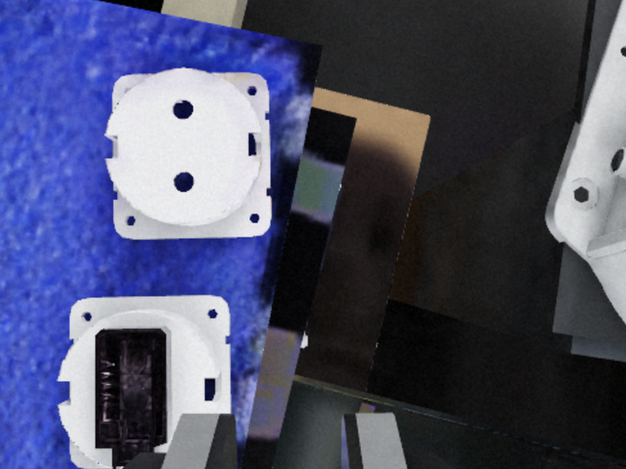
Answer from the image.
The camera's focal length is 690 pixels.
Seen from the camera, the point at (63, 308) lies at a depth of twenty centimetres.
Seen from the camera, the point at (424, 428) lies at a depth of forty-six centimetres.
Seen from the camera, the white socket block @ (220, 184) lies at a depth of eighteen centimetres.
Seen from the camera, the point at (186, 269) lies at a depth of twenty centimetres.
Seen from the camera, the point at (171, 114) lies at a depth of eighteen centimetres.
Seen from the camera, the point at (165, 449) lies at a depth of eighteen centimetres.
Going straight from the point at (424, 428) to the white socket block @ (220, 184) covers thirty-two centimetres.
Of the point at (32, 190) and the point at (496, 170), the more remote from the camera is the point at (496, 170).
